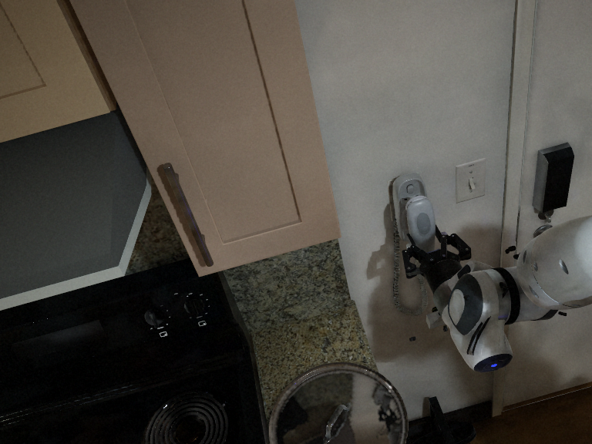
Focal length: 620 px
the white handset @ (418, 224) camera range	1.27 m
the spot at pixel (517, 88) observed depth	1.25 m
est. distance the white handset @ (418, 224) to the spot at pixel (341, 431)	0.49 m
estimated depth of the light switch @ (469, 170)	1.39 m
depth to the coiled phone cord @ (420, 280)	1.59 m
